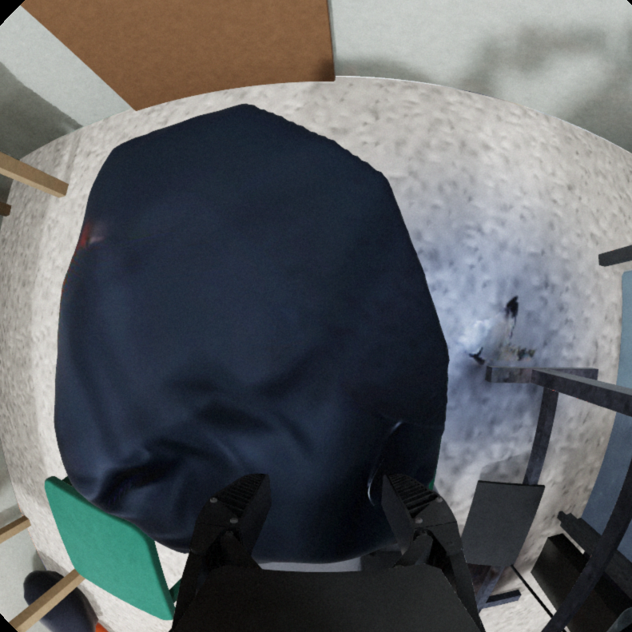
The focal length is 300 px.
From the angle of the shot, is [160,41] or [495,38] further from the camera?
[160,41]

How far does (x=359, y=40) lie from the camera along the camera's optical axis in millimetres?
649

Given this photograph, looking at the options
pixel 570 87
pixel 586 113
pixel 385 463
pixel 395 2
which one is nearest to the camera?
pixel 385 463

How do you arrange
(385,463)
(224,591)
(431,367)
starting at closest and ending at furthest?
(224,591), (385,463), (431,367)

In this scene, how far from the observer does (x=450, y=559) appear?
84mm

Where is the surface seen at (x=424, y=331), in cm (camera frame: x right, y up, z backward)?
(9.2, -1.3, -24.4)

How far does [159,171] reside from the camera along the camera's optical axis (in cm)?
24.3

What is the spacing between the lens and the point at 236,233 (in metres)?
0.241

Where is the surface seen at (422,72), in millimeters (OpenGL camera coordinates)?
(351, 829, -747)

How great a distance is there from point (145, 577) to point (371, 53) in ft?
4.968

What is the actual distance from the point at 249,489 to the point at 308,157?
0.257 m

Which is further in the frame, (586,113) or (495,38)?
(586,113)

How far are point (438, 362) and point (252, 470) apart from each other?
0.587 ft

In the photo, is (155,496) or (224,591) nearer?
(224,591)

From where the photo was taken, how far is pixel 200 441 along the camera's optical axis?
229 mm

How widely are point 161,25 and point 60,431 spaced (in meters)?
1.037

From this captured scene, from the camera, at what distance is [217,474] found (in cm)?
22.8

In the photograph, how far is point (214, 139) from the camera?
0.243m

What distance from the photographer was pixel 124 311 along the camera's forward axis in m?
0.231

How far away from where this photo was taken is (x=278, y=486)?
205mm

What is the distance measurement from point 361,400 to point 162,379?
0.164 metres

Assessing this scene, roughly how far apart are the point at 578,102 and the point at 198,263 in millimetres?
1332

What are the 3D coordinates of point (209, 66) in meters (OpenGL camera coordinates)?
(-0.369, 0.846, -0.739)
